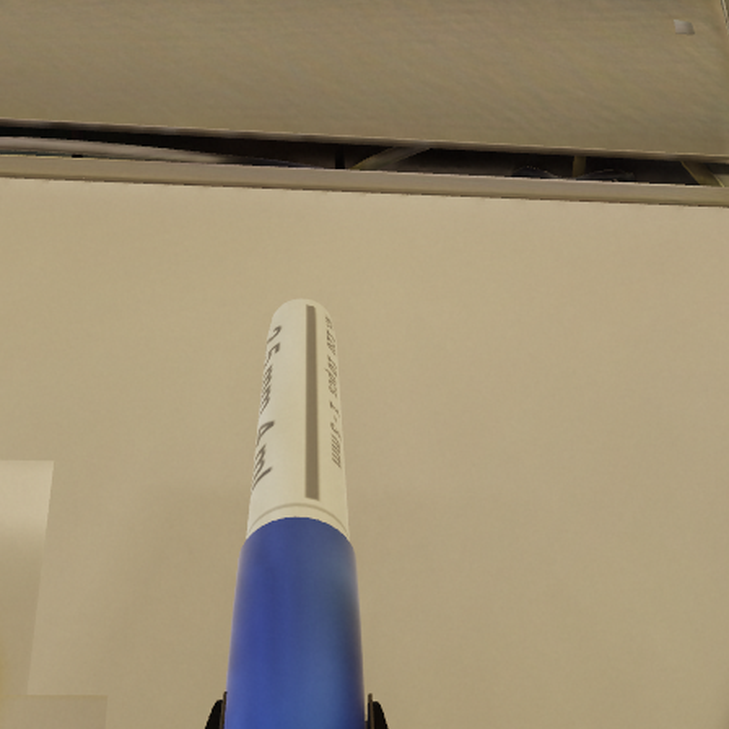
(1) How far are the pincers' tips from the cable hatch lid at (340, 28) in millimetres? Digits only.
Solution: 311
